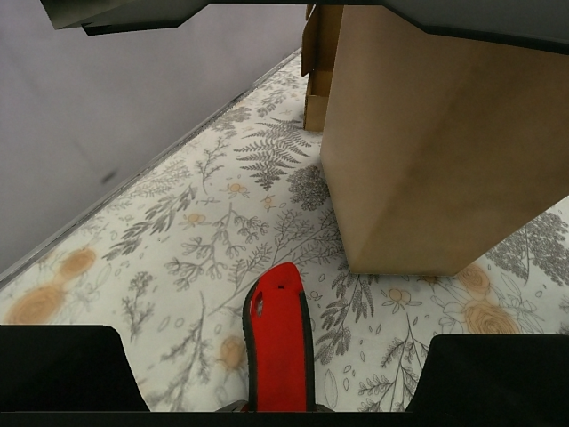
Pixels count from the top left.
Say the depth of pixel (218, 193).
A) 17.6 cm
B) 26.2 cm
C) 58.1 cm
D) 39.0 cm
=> B
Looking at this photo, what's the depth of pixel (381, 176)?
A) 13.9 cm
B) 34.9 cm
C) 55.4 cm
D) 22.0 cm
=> A
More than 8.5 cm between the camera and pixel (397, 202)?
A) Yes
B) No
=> A
